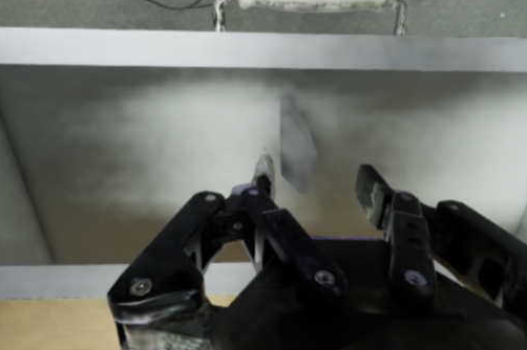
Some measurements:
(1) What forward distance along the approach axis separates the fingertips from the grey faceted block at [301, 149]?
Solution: 0.021 m
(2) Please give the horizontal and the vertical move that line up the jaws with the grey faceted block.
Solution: 0.006 m to the left; 0.011 m up
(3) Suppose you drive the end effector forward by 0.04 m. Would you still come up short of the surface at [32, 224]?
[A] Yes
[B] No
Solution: A
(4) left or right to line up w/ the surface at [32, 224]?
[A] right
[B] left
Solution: B
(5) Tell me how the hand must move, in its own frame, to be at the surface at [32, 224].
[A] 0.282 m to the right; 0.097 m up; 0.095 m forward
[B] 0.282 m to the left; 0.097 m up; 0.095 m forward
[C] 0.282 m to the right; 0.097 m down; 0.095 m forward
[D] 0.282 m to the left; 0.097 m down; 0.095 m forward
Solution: D
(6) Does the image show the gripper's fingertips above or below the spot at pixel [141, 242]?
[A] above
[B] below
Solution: A
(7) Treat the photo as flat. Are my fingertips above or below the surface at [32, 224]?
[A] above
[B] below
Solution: A
